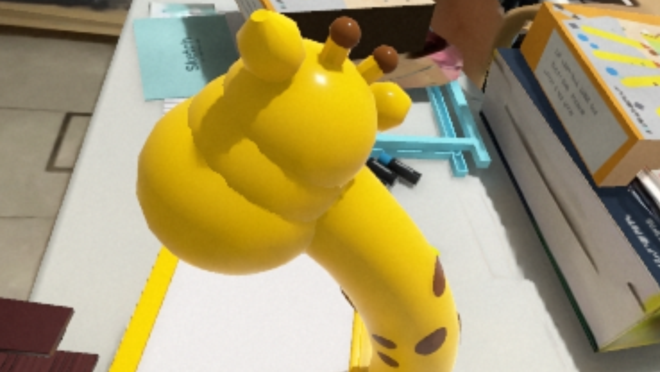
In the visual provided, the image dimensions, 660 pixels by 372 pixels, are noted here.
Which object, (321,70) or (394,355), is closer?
(321,70)

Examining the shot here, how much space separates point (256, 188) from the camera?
0.115 metres

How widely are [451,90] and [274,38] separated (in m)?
0.491

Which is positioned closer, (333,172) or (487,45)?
(333,172)

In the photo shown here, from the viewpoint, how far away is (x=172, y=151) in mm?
120

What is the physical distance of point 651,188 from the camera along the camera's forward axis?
1.080 ft

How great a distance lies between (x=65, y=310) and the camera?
234mm

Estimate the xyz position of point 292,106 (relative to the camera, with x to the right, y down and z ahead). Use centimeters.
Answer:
(-0.8, -1.8, 10.9)

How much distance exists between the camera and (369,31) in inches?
18.85

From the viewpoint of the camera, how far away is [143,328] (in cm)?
26.0

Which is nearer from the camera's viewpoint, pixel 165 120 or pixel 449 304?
pixel 165 120

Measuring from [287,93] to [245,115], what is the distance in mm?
11

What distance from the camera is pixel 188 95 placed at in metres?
0.511

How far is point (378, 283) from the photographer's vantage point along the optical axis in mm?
148

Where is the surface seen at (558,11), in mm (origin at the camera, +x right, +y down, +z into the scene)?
(235, -179, 436)

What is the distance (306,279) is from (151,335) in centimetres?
8.8

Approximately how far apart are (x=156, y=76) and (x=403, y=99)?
0.450 meters
